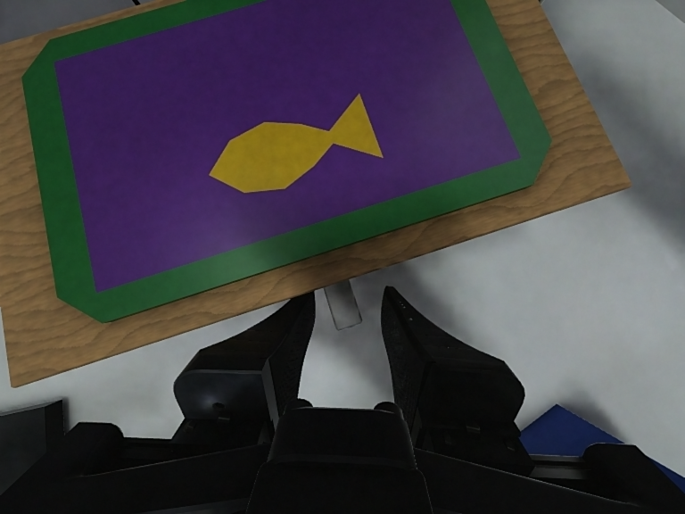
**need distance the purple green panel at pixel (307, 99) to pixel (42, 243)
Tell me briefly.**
Best guess: 5.0 inches.

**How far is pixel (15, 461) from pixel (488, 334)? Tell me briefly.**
roughly 15.0 inches

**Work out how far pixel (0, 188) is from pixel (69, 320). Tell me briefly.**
Roughly 2.6 inches in a straight line.

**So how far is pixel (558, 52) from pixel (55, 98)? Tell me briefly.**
About 8.8 inches, straight-line.

